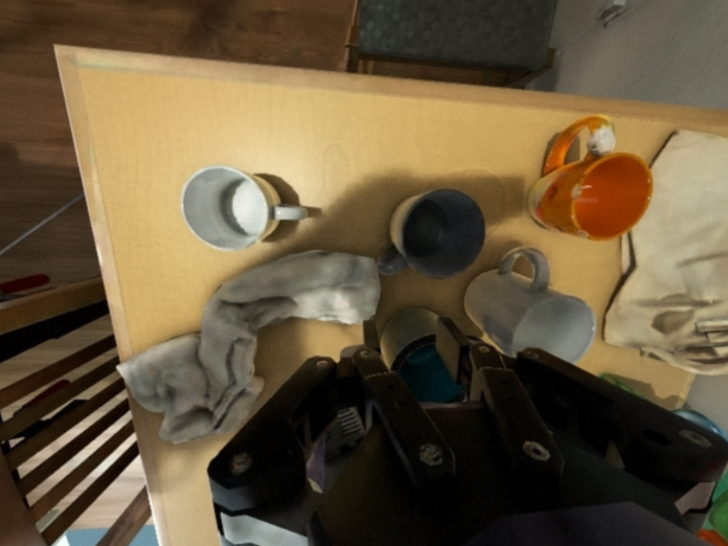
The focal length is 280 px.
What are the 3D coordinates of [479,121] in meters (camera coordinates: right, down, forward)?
(0.139, -0.180, 0.338)

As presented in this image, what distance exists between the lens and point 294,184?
33.7 centimetres

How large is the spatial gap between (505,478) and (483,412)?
0.93 inches

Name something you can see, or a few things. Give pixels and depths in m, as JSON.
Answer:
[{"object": "tall white mug", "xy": [506, 318], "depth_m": 0.284}, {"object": "orange mug", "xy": [581, 209], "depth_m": 0.350}, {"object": "grey mug", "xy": [457, 226], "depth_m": 0.331}]

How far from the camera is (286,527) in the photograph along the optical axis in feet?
0.205

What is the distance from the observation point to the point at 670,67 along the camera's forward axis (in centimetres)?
53.0

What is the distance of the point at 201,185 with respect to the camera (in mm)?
273

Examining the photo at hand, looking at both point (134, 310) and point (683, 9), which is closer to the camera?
point (134, 310)

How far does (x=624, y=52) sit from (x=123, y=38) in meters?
1.393

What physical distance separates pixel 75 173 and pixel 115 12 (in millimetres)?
528

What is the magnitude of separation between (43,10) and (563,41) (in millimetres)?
1547

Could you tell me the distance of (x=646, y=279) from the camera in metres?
0.372

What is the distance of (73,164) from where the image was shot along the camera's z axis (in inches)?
38.96

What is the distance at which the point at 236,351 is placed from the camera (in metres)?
0.312

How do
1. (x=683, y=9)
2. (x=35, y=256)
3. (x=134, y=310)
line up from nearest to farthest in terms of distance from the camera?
(x=134, y=310), (x=683, y=9), (x=35, y=256)

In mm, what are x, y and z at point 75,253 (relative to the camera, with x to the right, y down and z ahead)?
(-1081, -71, 1060)

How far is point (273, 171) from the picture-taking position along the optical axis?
332 mm

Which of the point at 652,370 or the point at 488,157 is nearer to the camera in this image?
the point at 488,157
